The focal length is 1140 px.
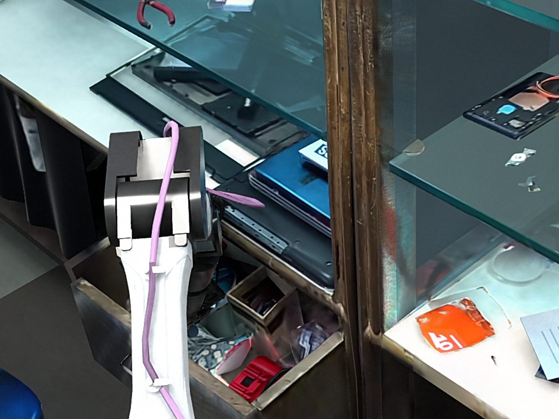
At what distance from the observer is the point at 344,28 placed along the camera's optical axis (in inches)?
43.80

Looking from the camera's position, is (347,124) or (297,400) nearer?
(347,124)

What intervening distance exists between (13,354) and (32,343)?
1.70 inches

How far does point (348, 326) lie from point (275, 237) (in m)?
0.15

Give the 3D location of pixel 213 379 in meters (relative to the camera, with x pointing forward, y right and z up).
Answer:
(1.369, -0.078, -0.204)

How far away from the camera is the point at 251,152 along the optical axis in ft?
5.28

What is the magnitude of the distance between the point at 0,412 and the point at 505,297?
2.055 ft

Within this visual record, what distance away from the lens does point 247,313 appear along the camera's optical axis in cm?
151.0

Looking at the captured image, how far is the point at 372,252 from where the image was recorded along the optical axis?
1238 mm

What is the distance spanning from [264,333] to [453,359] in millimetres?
320

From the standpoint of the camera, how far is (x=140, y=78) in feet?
5.87

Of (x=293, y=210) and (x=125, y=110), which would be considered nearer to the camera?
(x=293, y=210)

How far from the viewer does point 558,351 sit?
1.22m

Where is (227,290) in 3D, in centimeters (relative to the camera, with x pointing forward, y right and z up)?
(163.3, -7.4, -11.5)

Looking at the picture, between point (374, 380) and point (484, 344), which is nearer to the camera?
point (484, 344)

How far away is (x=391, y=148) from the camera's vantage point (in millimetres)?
1167

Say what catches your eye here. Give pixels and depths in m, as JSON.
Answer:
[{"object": "opened phone", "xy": [525, 100], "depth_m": 1.231}, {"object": "orange packet", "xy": [437, 323], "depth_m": 1.305}]

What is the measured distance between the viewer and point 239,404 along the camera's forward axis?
52.45 inches
